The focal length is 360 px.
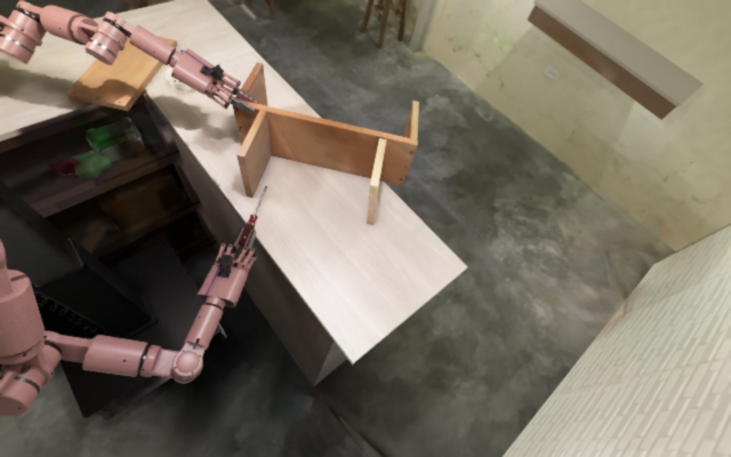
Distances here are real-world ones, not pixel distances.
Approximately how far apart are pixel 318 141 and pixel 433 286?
0.521 meters

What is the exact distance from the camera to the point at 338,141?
101.8cm

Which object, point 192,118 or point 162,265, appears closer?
point 192,118

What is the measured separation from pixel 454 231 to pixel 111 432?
7.027ft

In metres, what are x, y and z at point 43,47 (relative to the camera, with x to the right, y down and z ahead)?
(-1.090, -0.614, 1.220)

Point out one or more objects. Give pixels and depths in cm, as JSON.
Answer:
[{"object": "wooden board", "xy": [415, 106], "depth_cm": 106.8}]

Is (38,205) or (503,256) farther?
(503,256)

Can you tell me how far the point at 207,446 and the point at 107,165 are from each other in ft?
4.261

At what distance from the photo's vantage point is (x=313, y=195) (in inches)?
41.99

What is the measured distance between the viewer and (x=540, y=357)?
6.869ft

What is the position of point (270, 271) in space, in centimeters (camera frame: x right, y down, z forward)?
(-28.9, 13.0, 109.1)

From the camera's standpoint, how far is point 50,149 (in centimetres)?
140.3

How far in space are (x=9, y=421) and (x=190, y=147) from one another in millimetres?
1599

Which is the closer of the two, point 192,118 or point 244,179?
point 244,179

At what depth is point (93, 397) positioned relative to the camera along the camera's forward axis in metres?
1.420

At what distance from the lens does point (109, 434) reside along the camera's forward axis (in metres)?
1.622

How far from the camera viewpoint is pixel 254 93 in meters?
1.054

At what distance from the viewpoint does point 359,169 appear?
43.48 inches
